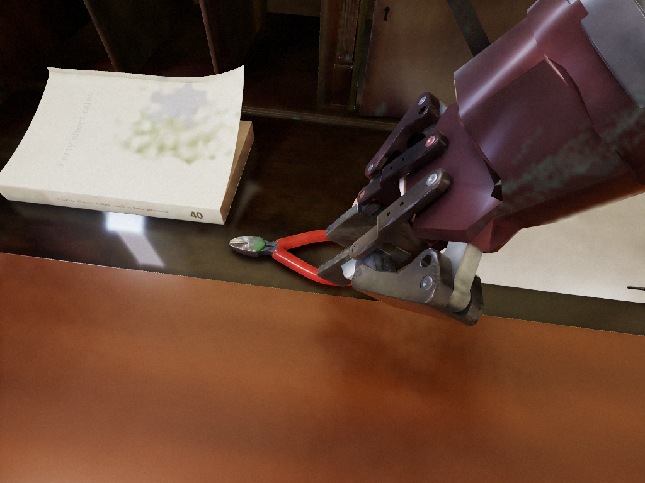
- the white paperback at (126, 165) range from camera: 30.5 centimetres
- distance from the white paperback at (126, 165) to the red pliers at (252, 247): 14.1 centimetres
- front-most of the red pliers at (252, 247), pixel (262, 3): The red pliers at (252, 247)
